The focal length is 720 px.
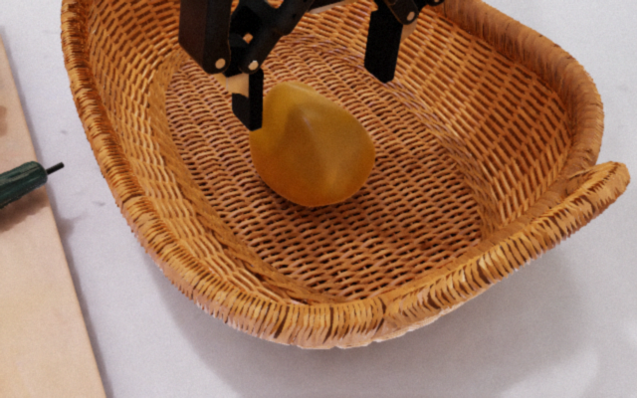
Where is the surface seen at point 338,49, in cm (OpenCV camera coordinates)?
(1.6, -11.5, 55.3)

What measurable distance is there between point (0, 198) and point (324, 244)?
0.174 meters

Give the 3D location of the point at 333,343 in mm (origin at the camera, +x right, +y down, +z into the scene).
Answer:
(7, 61, 304)

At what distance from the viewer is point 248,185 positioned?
43.9 cm

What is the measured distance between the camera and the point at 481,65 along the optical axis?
476mm

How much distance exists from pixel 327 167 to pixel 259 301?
113 millimetres

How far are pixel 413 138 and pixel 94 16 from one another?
0.223 m

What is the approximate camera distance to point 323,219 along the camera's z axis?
1.396 ft

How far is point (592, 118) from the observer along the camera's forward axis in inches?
14.62

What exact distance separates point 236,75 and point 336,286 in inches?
4.92

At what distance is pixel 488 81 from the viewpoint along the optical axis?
473mm

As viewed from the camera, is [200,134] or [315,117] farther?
[200,134]

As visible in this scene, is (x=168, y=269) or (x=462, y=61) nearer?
(x=168, y=269)

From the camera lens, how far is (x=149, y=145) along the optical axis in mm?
452

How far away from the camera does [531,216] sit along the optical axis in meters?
0.328

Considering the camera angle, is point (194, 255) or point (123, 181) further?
point (194, 255)

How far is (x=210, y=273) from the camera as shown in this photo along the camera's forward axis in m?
0.311
